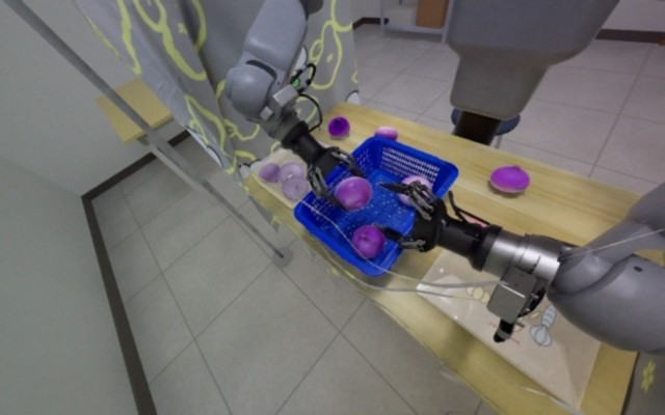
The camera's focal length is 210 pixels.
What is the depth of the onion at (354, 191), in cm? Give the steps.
Actual size: about 7.1 cm
Edges: (341, 204), (367, 180)
Size in the image = sqrt((367 - 341)^2 + (204 - 180)^2) = 35 px
Depth = focal length * actual size / size in the image = 210 * 7.1 / 35 = 42.6 cm
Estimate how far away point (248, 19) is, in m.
0.579
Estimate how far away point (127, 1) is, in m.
0.398
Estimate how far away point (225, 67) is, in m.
0.584
